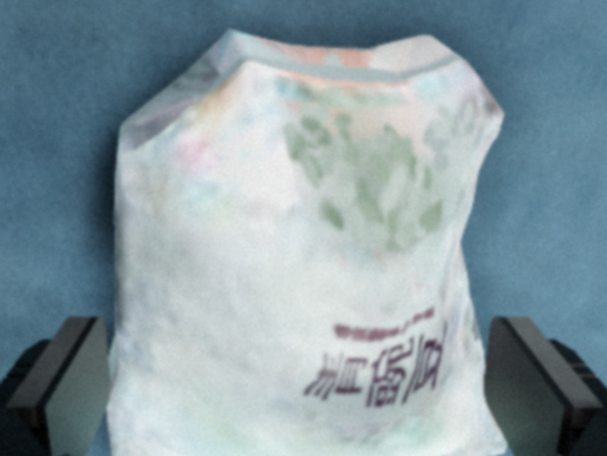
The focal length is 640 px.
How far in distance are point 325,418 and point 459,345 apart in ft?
0.15

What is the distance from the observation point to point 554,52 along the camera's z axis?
6.48 inches

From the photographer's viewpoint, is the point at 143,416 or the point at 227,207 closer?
the point at 227,207

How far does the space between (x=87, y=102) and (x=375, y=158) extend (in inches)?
3.17

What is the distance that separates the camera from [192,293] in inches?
5.47

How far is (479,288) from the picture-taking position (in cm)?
18.5

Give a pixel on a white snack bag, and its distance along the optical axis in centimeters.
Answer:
(293, 185), 13.0 centimeters

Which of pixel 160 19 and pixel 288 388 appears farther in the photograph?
pixel 160 19

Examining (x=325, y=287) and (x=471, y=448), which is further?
(x=471, y=448)

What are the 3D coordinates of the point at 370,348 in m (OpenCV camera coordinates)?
(0.013, 0.024, 0.129)

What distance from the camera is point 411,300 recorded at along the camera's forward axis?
13.3cm

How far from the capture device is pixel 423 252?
13.4 cm

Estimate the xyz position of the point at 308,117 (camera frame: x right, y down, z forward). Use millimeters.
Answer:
(1, -23, 132)

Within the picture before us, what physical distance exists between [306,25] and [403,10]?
0.079 feet

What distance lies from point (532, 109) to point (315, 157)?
7.1 centimetres

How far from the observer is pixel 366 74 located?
0.14 meters

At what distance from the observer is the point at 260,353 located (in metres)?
0.13

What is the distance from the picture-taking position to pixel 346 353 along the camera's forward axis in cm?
12.8
